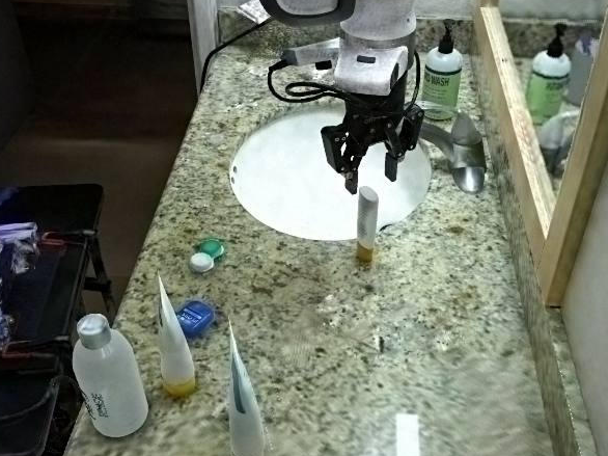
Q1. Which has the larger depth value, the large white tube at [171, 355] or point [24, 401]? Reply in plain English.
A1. For the large white tube at [171, 355] versus point [24, 401], the deeper object is point [24, 401].

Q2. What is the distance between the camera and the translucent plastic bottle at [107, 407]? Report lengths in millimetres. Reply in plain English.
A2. Measured from the camera, the translucent plastic bottle at [107, 407] is 775 millimetres away.

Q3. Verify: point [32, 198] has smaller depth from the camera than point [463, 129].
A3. no

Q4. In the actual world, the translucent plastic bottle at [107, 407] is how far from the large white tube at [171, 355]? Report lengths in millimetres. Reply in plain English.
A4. A string stretched from the translucent plastic bottle at [107, 407] to the large white tube at [171, 355] would measure 86 millimetres.

